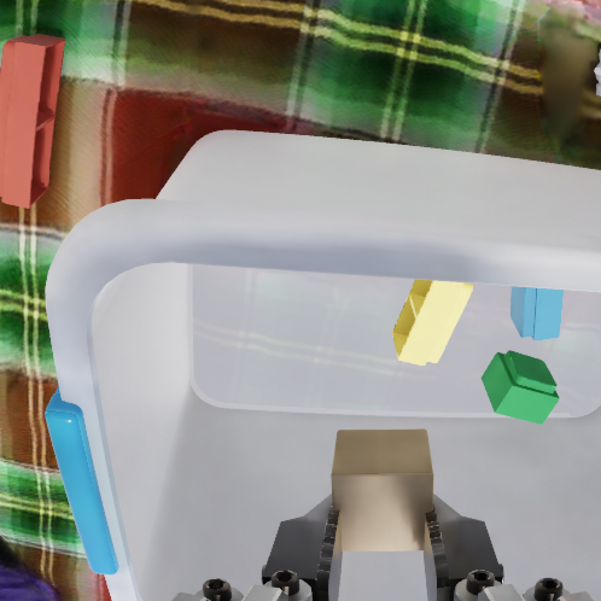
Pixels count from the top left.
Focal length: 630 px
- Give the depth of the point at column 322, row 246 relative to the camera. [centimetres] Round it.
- 13 cm
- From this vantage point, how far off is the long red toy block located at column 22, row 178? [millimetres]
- 236 mm
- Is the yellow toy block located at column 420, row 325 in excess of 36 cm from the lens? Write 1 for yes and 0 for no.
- 0
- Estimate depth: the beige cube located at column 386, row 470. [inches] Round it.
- 6 in
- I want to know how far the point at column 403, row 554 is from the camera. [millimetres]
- 250 mm
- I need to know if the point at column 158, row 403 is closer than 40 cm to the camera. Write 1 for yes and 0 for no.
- 1
